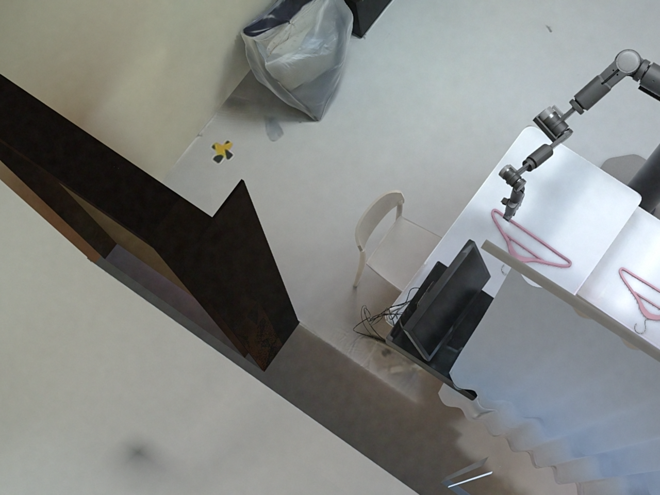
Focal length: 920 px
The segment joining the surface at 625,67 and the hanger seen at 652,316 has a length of 1.1 meters.
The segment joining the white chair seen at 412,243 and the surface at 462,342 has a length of 0.7 meters.
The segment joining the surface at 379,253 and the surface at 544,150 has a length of 1.0 meters.
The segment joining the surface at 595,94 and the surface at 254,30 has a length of 1.8 meters.
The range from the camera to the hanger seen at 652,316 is 4.0 meters.
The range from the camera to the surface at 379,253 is 4.3 meters.
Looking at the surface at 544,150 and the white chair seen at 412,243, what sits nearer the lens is the surface at 544,150.
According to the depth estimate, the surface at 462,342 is 3.8 meters from the camera.
